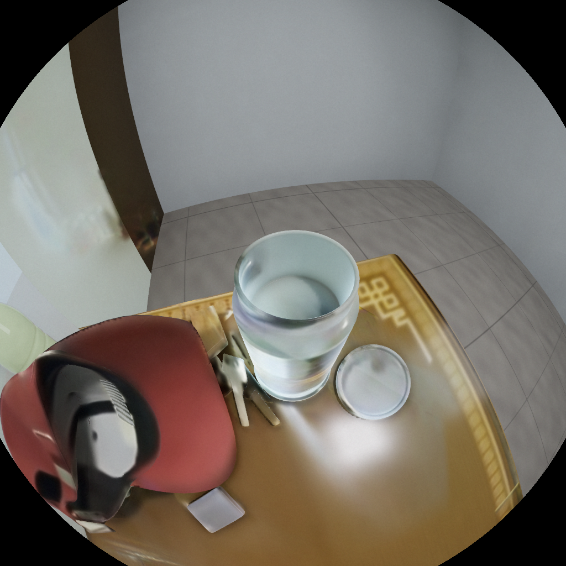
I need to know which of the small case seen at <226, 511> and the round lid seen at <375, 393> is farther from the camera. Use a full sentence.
Comparing the round lid seen at <375, 393> and the small case seen at <226, 511>, the more distant object is the round lid.
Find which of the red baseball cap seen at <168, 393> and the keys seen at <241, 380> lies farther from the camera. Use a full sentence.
Comparing how far the red baseball cap seen at <168, 393> and the keys seen at <241, 380> are from the camera, the farther is the keys.
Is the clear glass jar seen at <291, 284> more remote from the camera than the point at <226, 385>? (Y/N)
N
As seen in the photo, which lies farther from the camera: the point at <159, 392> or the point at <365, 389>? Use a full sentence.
Of the point at <159, 392> and the point at <365, 389>, the one sitting further away is the point at <365, 389>.
